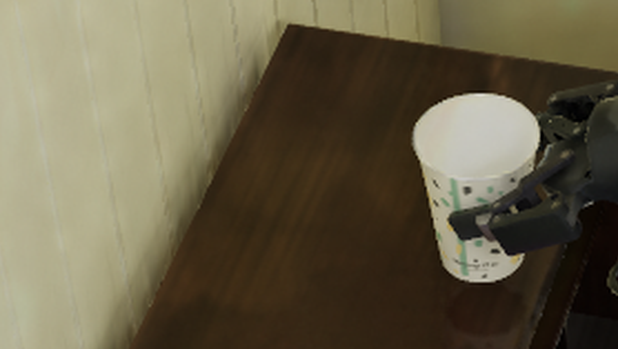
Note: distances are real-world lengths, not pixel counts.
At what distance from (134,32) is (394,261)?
0.833 ft

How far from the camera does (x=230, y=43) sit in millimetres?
2429

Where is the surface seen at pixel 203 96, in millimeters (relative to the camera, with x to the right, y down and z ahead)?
(-80, -59, 2388)

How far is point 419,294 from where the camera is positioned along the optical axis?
7.409 ft

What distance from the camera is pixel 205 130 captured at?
2.406 m

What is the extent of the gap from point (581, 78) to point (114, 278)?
1.327 ft

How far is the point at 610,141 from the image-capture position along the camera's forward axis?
209.5 cm

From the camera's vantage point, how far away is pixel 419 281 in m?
2.268

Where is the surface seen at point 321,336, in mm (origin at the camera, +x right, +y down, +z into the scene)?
(9, 114, 2236)

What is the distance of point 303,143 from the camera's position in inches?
93.82

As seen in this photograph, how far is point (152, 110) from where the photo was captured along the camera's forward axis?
228.3 centimetres

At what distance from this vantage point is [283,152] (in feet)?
7.800

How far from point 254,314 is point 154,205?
124mm

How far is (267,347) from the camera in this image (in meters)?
2.232

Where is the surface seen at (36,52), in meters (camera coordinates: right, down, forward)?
(-0.176, -0.079, 2.047)

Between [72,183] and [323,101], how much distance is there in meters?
0.324

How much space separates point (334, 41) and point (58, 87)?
0.416m

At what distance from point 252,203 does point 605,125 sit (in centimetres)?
34.2
